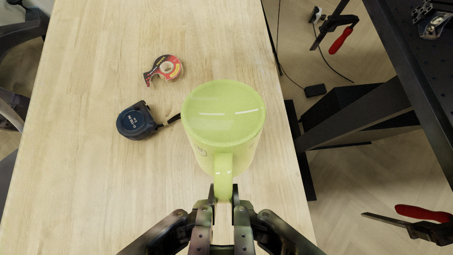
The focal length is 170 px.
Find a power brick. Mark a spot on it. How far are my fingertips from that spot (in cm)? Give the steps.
Where the fingertips would meet: at (223, 191), depth ≈ 18.1 cm
Power brick: at (319, 87), depth ≈ 107.6 cm
Ahead = object depth − fingertip depth = 107.6 − 18.1 = 89.5 cm
Right of the fingertips ≈ 60.1 cm
Down from the fingertips ≈ -32.8 cm
Total distance = √(ahead² + right² + down²) = √(89.5² + 60.1² + (-32.8)²) = 112.7 cm
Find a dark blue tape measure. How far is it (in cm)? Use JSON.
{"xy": [134, 129], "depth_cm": 28.7}
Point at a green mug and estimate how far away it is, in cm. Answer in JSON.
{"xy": [207, 122], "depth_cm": 15.8}
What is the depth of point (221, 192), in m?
0.15
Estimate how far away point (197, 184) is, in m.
0.29
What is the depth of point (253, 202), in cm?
28.5
